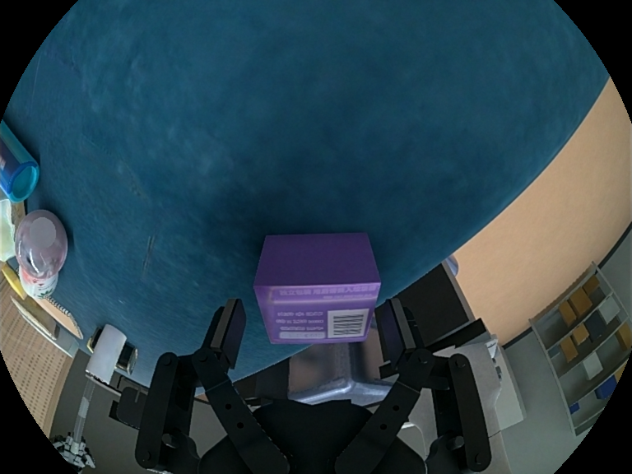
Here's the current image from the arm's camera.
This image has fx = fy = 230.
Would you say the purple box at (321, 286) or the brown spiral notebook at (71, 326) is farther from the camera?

brown spiral notebook

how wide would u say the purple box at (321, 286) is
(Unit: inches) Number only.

2.6

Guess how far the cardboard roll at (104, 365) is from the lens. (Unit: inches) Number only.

8.5

